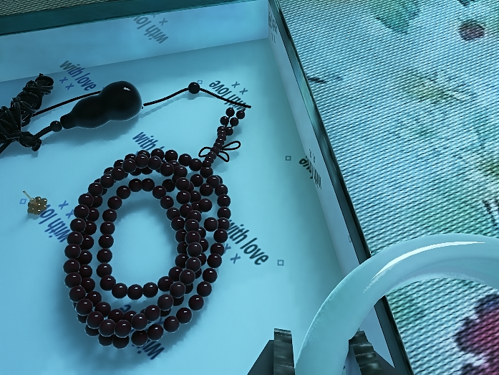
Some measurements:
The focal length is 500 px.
Operator: Say the move that gets the fingers lined up with the stud earring. Answer in metres. Format: JSON Use signs: + is right and down.
Robot: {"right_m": -0.103, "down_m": -0.003}
Operator: How far forward, along the gripper's axis, is the black cord pendant from the tips of the jaws? Answer in metres. Format: JSON
Robot: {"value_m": 0.127}
Operator: sideways offset the black cord pendant vs gripper
Answer in metres. Format: JSON Positive means right.
Robot: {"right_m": -0.074}
